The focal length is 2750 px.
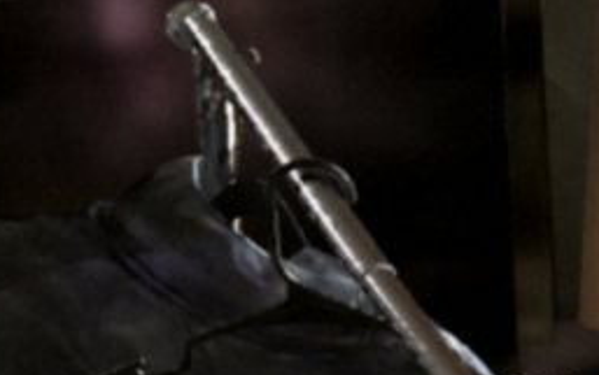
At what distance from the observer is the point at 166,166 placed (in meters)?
1.852

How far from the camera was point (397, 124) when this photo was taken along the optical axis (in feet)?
10.073

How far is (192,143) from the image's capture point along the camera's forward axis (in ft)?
10.131

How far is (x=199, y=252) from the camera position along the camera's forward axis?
72.20 inches

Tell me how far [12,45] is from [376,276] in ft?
5.030

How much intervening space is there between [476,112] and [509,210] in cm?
13.1

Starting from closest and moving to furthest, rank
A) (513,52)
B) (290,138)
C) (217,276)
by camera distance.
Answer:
(290,138) → (217,276) → (513,52)

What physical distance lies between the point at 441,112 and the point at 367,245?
148.7cm

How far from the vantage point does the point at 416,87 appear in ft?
9.996

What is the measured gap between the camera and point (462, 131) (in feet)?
10.081

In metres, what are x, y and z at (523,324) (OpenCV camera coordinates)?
(0.259, 0.159, 3.185)

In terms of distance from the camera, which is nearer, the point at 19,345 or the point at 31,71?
the point at 19,345

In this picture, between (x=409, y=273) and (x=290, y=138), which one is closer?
(x=290, y=138)

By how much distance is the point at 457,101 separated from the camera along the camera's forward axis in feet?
10.020

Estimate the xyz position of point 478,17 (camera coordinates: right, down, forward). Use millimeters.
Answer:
(196, -186, 3003)

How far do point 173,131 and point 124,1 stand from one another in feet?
0.552

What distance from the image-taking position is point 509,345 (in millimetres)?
3209
